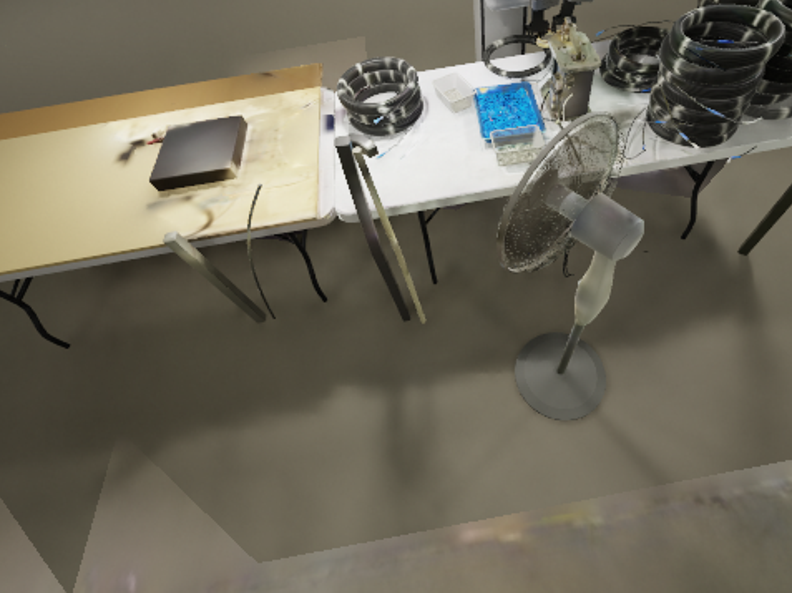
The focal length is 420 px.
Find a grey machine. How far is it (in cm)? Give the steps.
Location: (572, 100)
Edges: (562, 122), (577, 31)
Size in pixels = sqrt((577 - 562)^2 + (122 - 31)^2) = 92 px
Real size ≈ 31.3 cm
Distance = focal length * real size / size in pixels = 420 * 31.3 / 92 = 142.9 cm
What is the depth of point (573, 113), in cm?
155.7
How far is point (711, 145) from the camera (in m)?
1.421
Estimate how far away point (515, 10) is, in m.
1.855
